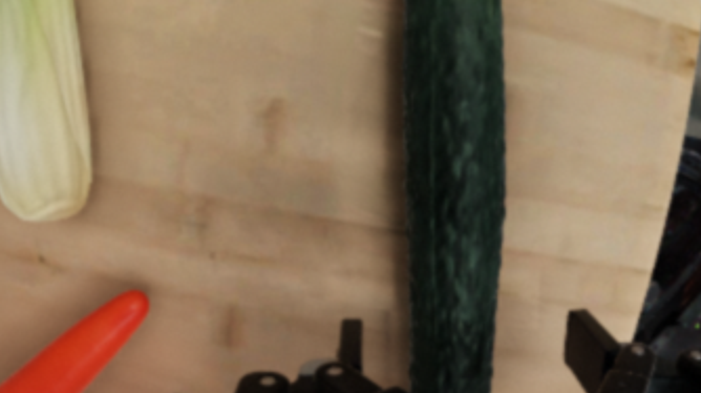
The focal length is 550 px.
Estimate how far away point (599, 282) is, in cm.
25.0
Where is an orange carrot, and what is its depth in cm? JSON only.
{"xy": [57, 373], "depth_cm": 21.9}
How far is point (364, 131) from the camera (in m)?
0.233
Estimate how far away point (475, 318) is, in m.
0.210
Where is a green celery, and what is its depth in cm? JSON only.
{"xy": [30, 28], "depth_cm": 18.8}
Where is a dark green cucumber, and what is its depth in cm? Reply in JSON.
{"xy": [448, 175], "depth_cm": 19.7}
